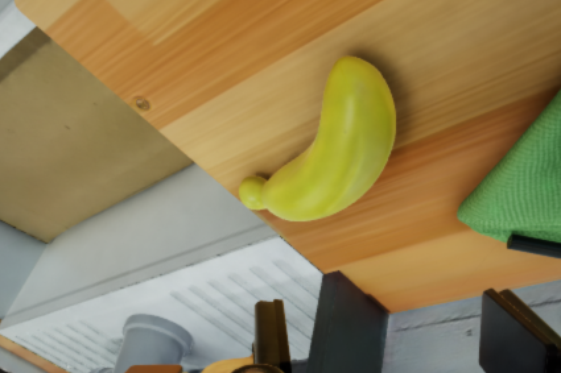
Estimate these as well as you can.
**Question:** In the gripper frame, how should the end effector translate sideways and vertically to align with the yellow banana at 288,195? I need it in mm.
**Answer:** left 18 mm, up 11 mm

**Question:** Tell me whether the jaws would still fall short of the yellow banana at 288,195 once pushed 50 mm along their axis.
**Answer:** yes

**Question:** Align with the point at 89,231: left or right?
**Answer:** left

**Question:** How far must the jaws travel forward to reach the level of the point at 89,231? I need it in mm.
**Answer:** about 370 mm

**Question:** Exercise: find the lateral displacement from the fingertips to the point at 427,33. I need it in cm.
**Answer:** right 2.7 cm

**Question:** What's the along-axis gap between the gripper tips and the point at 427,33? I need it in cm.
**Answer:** about 7.2 cm

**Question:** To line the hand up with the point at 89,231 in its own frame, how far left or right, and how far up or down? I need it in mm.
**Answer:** left 167 mm, down 83 mm

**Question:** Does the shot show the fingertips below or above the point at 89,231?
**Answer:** below

